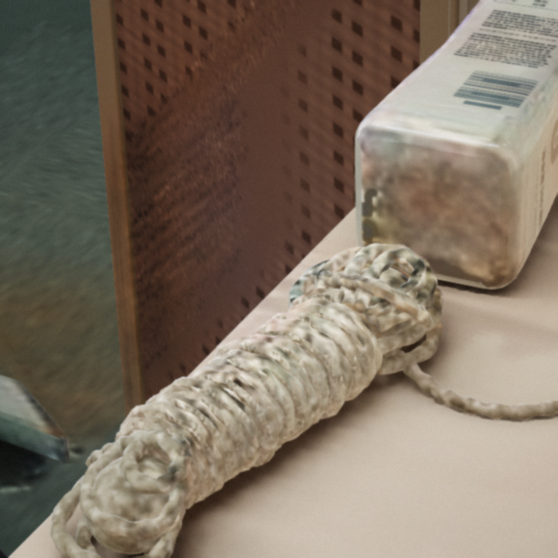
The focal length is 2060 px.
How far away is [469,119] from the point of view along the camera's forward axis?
0.675 metres

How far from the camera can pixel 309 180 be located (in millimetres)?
1304

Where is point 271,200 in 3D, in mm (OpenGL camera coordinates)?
(-5, 51, -1359)

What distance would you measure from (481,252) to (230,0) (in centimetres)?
66.8

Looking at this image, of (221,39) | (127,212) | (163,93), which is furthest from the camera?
(127,212)

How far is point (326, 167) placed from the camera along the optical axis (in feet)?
4.195

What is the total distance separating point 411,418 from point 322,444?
3.0cm

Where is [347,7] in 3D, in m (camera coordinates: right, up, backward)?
(0.040, 0.158, -1.196)

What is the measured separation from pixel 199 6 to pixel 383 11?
0.231 m

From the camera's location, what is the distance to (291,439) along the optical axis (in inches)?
24.51

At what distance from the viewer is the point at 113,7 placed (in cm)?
148.2

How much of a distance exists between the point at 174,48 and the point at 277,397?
2.748 feet

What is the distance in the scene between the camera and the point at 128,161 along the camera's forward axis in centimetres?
154.7

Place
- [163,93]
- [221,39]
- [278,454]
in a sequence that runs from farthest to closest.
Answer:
[163,93] → [221,39] → [278,454]

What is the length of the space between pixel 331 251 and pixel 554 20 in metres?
0.120

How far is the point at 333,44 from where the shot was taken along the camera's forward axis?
4.015 ft

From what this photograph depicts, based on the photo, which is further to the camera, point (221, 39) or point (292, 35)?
point (221, 39)

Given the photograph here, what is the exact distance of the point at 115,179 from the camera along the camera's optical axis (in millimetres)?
1569

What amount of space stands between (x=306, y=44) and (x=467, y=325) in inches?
23.55

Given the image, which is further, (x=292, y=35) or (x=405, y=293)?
(x=292, y=35)

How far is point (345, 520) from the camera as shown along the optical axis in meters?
0.594

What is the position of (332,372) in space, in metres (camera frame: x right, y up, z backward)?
(0.016, -0.028, -0.618)

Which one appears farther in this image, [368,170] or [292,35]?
[292,35]
